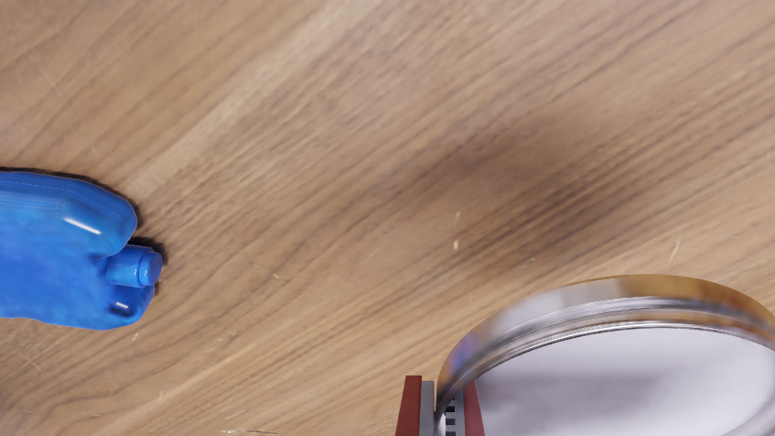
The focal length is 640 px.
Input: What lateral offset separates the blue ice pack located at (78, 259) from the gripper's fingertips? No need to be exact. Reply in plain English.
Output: Looks like 16 centimeters to the left.
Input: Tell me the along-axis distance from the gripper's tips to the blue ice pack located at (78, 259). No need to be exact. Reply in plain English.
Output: Close to 13 centimeters.
